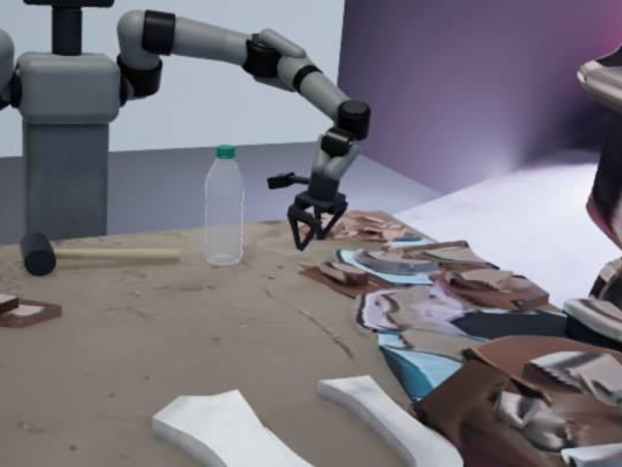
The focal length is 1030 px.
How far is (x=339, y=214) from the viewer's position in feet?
6.580

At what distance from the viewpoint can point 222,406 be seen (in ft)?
4.618

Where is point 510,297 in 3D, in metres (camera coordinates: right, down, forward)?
(0.371, 0.118, 1.913)

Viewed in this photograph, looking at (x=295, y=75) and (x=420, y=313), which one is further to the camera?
(x=295, y=75)

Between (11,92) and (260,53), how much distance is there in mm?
500

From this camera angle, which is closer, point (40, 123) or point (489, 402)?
point (489, 402)

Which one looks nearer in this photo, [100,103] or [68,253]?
[68,253]

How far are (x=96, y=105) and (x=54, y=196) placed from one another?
21.6cm

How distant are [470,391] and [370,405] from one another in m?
0.142

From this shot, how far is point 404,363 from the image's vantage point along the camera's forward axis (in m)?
1.636

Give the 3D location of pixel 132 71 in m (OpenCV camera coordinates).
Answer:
(-0.367, -0.332, 2.125)

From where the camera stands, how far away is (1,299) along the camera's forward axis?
166.5cm

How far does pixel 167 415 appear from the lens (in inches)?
54.26

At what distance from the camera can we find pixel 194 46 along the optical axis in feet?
6.891

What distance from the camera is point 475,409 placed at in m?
1.405

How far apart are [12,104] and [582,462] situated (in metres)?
1.330

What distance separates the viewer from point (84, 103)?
208.1 centimetres
